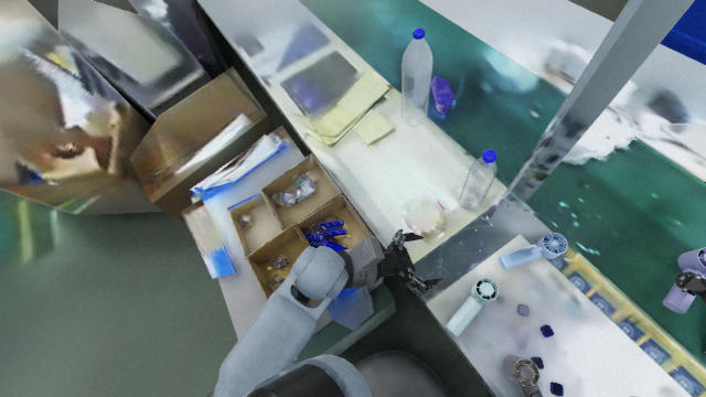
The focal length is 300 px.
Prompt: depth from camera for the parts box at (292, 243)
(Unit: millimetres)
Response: 929 mm.

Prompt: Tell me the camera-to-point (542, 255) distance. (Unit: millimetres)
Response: 742 mm.

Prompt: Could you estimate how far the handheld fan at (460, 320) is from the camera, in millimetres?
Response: 701 mm.

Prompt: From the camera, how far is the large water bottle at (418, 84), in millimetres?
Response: 855 mm.

